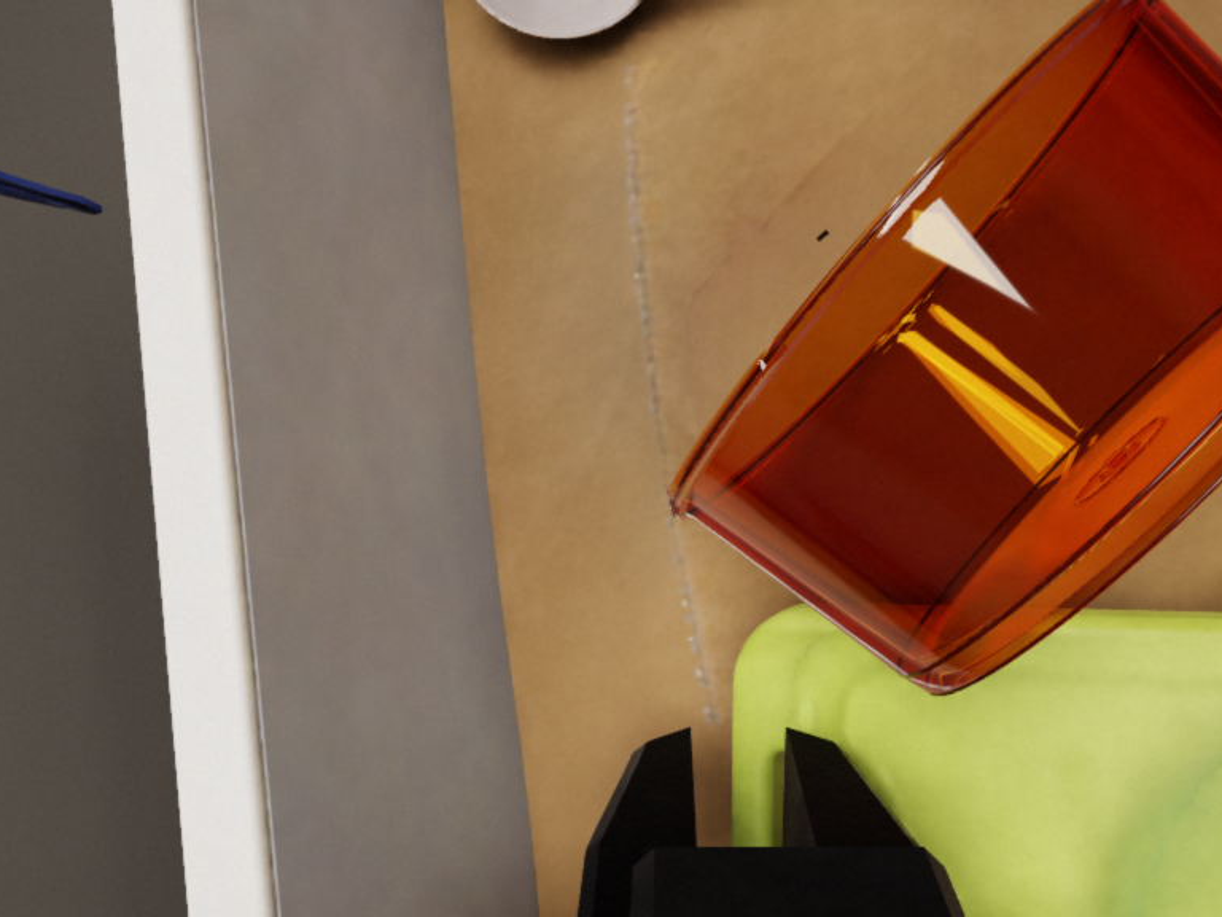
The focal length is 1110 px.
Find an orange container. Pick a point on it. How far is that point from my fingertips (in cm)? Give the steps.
Where the fingertips would meet: at (736, 798), depth ≈ 17.6 cm
Orange container: at (904, 497), depth ≈ 10.8 cm
Ahead = object depth − fingertip depth = 10.8 − 17.6 = -6.8 cm
Right of the fingertips ≈ 1.2 cm
Down from the fingertips ≈ -5.0 cm
Distance = √(ahead² + right² + down²) = √((-6.8)² + 1.2² + (-5.0)²) = 8.5 cm
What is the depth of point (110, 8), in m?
1.217
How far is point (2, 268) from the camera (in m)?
1.264
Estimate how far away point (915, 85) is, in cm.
18.7
